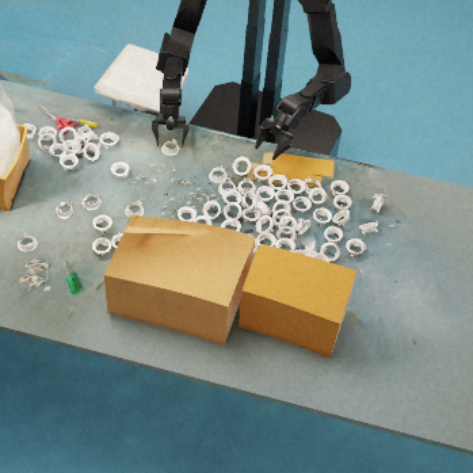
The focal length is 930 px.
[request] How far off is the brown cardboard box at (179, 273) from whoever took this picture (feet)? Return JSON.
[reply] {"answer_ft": 8.8}
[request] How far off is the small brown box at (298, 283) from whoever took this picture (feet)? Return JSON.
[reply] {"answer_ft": 8.8}
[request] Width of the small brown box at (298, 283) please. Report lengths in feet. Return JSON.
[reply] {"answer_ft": 1.0}
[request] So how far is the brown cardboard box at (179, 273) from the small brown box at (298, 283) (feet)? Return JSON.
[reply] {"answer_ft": 1.1}
